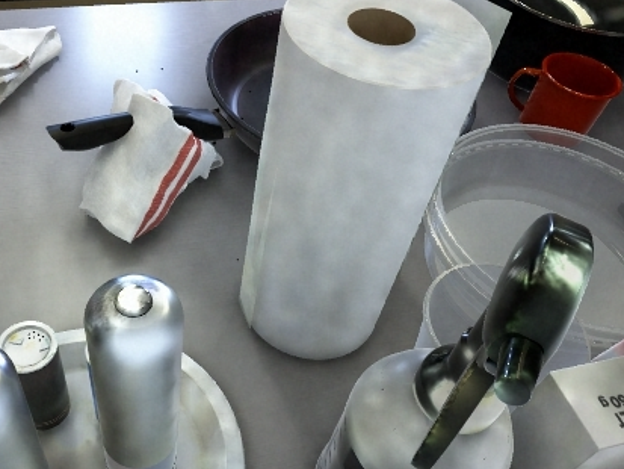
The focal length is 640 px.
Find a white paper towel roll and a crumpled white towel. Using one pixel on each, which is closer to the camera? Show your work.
White paper towel roll: pixel (390, 80), depth ≈ 34.3 cm
Crumpled white towel: pixel (147, 176), depth ≈ 61.4 cm
Compare the depths: 34.3 < 61.4
Closer: white paper towel roll
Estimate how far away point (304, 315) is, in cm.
50.5
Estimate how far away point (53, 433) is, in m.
0.49
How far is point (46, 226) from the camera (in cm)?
62.3
